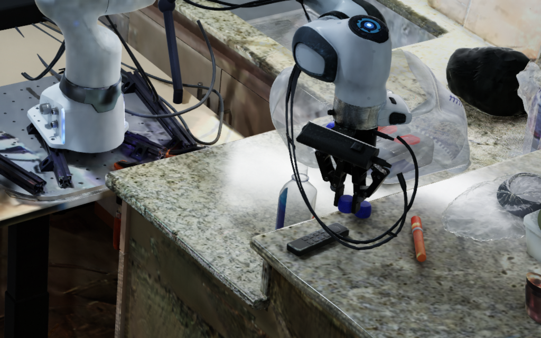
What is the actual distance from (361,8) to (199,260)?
1.804 feet

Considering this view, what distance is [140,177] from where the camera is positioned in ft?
11.112

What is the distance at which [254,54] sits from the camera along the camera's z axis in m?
3.909

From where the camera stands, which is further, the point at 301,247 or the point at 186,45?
the point at 186,45

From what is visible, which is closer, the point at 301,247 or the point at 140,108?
the point at 301,247

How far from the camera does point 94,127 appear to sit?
353.9 cm

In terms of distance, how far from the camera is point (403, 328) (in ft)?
9.234

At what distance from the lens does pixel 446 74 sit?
3904 mm

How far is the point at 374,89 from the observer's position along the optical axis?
290.4 cm

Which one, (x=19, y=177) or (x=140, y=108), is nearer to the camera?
(x=19, y=177)

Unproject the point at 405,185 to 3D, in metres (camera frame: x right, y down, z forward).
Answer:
(0.221, 0.026, 2.878)

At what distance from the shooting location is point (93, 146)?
139.84 inches

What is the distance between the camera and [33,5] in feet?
13.518

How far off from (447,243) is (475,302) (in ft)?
0.602

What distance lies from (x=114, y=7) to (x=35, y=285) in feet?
2.019

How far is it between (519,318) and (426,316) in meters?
0.155

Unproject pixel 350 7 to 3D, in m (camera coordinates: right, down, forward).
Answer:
(0.135, -0.276, 3.000)

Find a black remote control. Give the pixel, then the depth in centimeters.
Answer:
[298, 244], 298.2 centimeters
